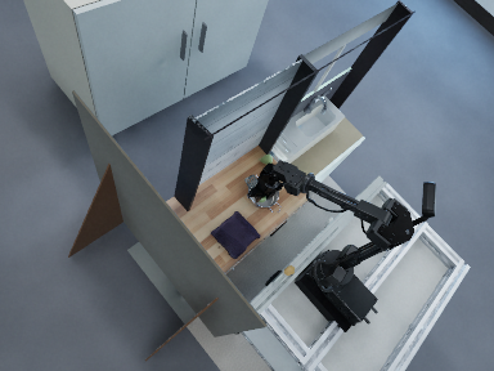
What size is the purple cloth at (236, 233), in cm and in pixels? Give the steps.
True size ≈ 10.4 cm
Edges: (222, 246), (249, 223)
Apparent size = √((249 - 222)² + (246 - 223)²) = 35 px
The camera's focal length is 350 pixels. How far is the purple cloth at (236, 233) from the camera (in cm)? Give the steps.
Depth = focal length × true size / apparent size = 350 × 10.4 / 35 = 104.0 cm
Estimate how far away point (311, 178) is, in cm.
77.0
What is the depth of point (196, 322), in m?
1.356
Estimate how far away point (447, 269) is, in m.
1.210
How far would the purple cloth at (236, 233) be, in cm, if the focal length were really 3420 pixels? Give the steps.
Depth = focal length × true size / apparent size = 3420 × 10.4 / 35 = 1016.2 cm
